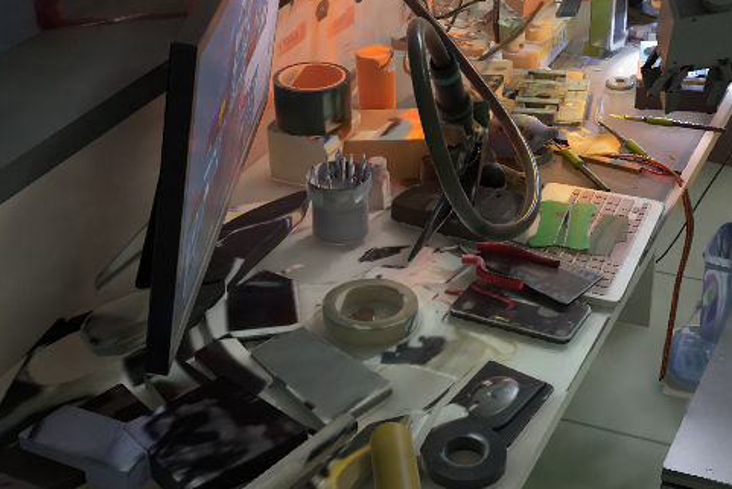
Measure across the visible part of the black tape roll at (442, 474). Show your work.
True size ~ 7.7 cm
Opposite edges: (421, 457), (506, 457)
Size in pixels = 506 - 421 = 85 px
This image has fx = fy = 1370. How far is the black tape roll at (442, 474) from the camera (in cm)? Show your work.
Depth = focal length * true size / size in pixels = 1370 * 7.7 / 85 = 124.1 cm
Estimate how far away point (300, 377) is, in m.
1.37
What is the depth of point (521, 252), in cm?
154.4
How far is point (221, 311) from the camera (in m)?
1.49
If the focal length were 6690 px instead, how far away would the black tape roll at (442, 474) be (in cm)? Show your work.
Depth = focal length * true size / size in pixels = 6690 * 7.7 / 85 = 606.0 cm
